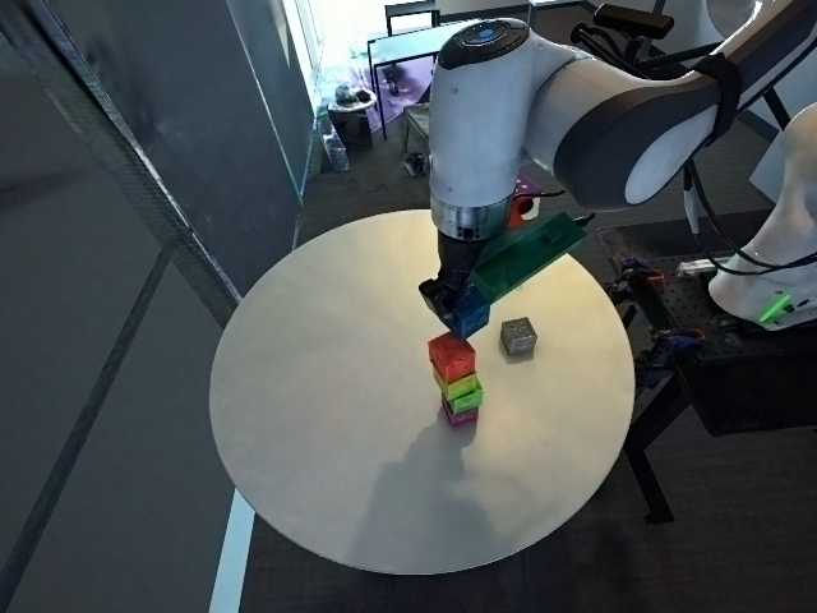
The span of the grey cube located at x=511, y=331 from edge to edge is 7 cm.
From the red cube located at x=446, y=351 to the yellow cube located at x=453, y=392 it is 9 cm.
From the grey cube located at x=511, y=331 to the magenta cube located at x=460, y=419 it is 21 cm.
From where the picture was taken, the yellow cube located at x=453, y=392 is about 65 cm away.
